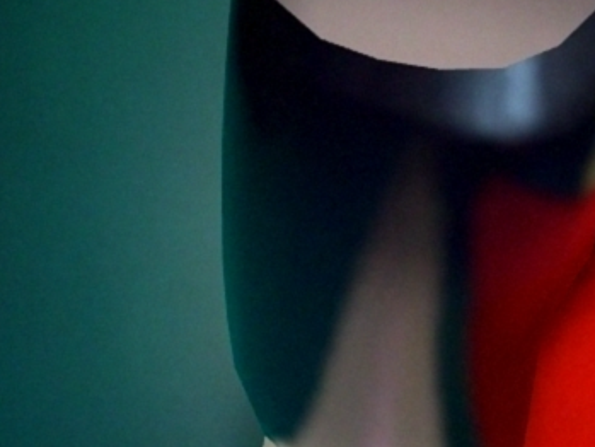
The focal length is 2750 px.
**Question:** Report the depth value at the black curved cylinder at <462, 145>. [inches] Return JSON.
**Answer:** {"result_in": 14.4}

**Question:** Report the depth value at the spot at pixel <372, 2>. [inches] Return JSON.
**Answer:** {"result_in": 14.3}

**Question:** Report the depth value at the spot at pixel <392, 437>. [inches] Return JSON.
**Answer:** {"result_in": 18.8}

**Question:** Report the depth value at the spot at pixel <563, 28>. [inches] Return JSON.
**Answer:** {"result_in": 14.2}

**Question:** Report the depth value at the spot at pixel <152, 91>. [inches] Return JSON.
**Answer:** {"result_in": 22.8}

